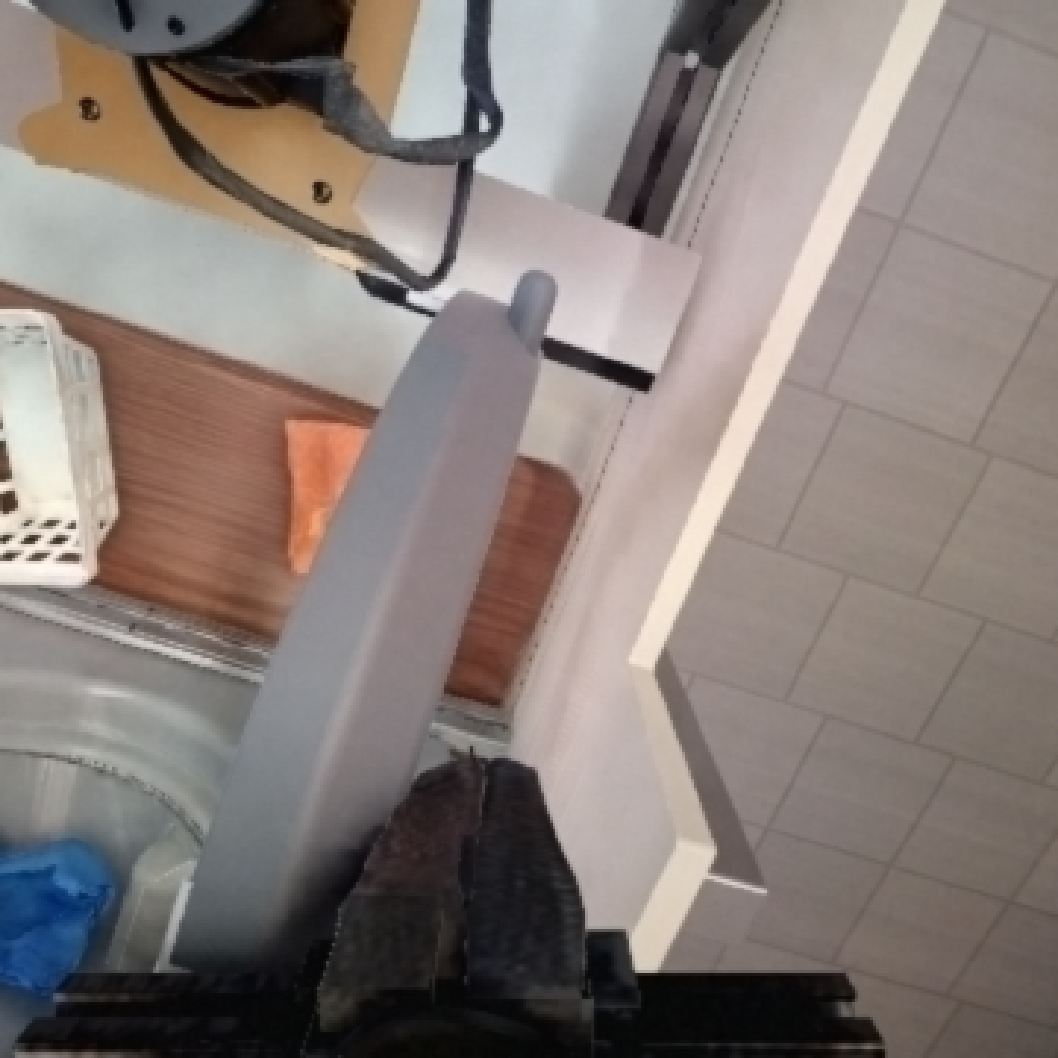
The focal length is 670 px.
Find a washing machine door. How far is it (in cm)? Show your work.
Location: (351, 650)
Edges: (294, 600), (452, 661)
Span in pixels = √((452 − 294)² + (661 − 600)²) = 169 px
True span ≈ 2.7 cm
Depth = focal length × true span ÷ span in pixels = 670 × 2.7 ÷ 169 = 10.7 cm
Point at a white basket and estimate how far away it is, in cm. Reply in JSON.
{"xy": [36, 409], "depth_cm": 40.9}
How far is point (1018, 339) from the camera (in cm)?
121.2
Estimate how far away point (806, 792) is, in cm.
148.6
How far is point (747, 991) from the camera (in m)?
0.083
